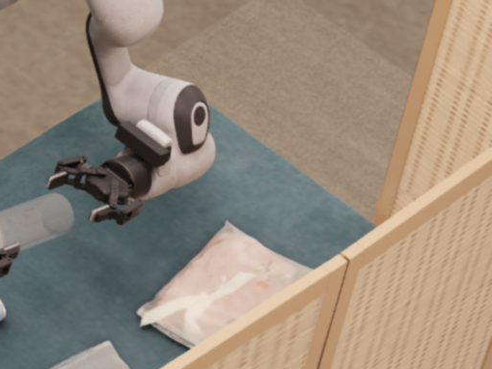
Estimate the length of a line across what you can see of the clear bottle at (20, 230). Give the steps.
Physical size ≈ 6.6 cm
Edge pixels: (12, 206), (27, 248)
Size in the image = √((27 − 12)² + (248 − 206)²) = 45 px
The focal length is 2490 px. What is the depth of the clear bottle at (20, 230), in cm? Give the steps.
Distance = focal length × physical size / size in the image = 2490 × 6.6 / 45 = 365.2 cm
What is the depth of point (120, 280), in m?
4.137
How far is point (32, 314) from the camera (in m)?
4.057
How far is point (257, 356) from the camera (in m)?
2.861
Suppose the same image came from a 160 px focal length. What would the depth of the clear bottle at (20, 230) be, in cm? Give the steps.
Distance = focal length × physical size / size in the image = 160 × 6.6 / 45 = 23.5 cm
